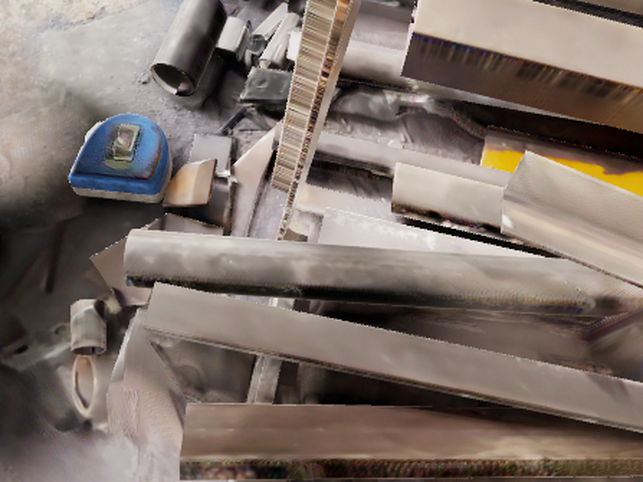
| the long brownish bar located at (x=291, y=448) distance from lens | 41 cm. |
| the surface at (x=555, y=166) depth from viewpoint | 39 cm. |
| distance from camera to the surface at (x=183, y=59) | 54 cm. |
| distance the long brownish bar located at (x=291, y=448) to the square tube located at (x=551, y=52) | 30 cm. |
